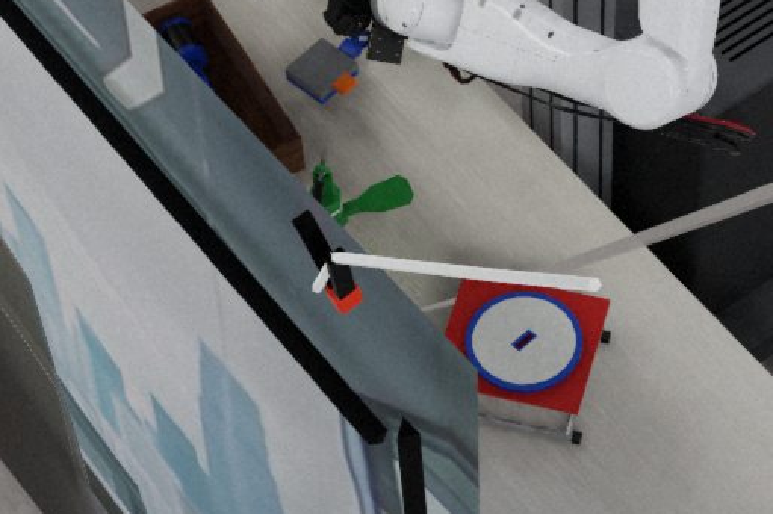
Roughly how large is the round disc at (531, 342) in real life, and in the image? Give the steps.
Actual size ≈ 13.4 cm
Edges: (466, 342), (582, 342)
Size in pixels = 582 − 466 = 116 px
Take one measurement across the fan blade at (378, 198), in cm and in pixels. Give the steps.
Actual size ≈ 8.2 cm
Edges: (346, 212), (409, 186)
Size in pixels = √((409 − 346)² + (212 − 186)²) = 68 px
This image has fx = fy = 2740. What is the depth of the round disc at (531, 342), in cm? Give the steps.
Distance = focal length × actual size ÷ size in pixels = 2740 × 13.4 ÷ 116 = 316.5 cm
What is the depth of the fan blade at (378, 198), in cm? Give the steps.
Distance = focal length × actual size ÷ size in pixels = 2740 × 8.2 ÷ 68 = 330.4 cm
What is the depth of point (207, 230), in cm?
197.3
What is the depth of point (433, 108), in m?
3.503
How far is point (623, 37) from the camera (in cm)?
366.2
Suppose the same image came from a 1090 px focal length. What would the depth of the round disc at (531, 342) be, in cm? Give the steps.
Distance = focal length × actual size ÷ size in pixels = 1090 × 13.4 ÷ 116 = 125.9 cm
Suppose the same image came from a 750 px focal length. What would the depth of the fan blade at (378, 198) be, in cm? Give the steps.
Distance = focal length × actual size ÷ size in pixels = 750 × 8.2 ÷ 68 = 90.4 cm
